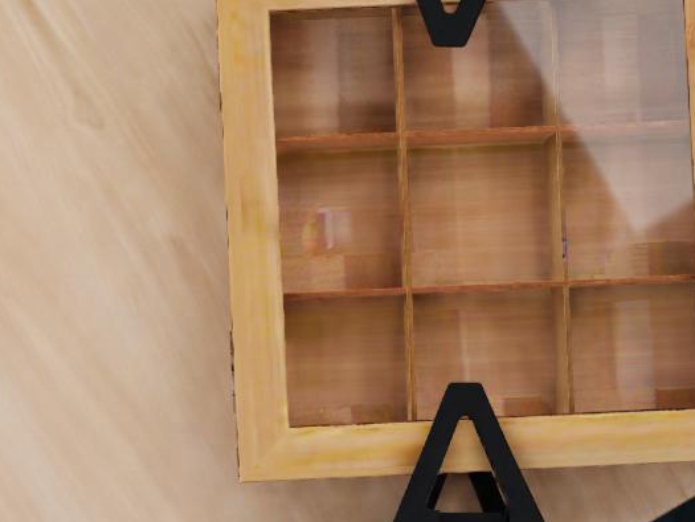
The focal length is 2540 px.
**Question:** Find the distance between the spot at pixel x=514, y=459 and the camera. Answer in inches.
**Answer:** 43.2

**Question:** In the actual world, the spot at pixel x=25, y=512 is how far from the light wooden tea box @ x=397, y=240 (inches)?
**Answer:** 9.5

**Question:** How far does the spot at pixel x=689, y=93 lie from the point of view of this shot (inches)?
**Answer:** 43.9

**Question:** I want to know how far the spot at pixel x=514, y=459 is from the spot at pixel x=689, y=93. Answer in inches.
**Answer:** 7.0

